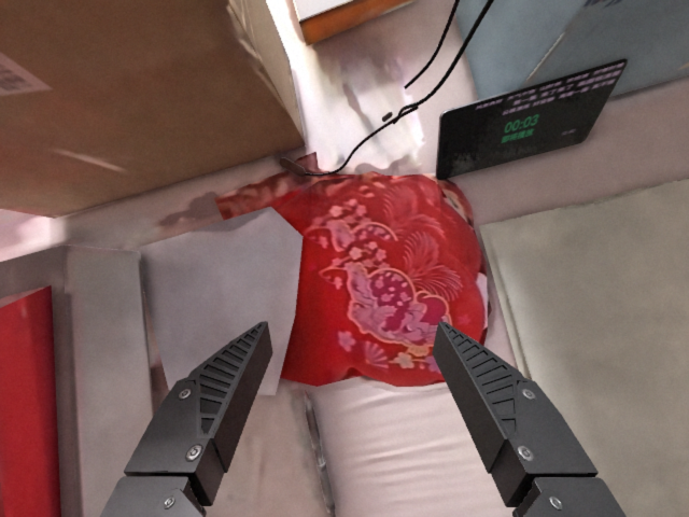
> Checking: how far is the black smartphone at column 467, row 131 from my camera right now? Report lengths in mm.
220
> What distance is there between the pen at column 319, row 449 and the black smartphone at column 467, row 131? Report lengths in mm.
370
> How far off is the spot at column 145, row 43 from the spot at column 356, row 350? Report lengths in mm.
306
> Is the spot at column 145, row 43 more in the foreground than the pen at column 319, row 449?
Yes.
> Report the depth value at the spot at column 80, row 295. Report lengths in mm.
230
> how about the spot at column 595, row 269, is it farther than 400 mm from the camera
No.
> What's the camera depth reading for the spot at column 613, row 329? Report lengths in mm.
222
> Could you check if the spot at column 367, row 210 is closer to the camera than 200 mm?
No.
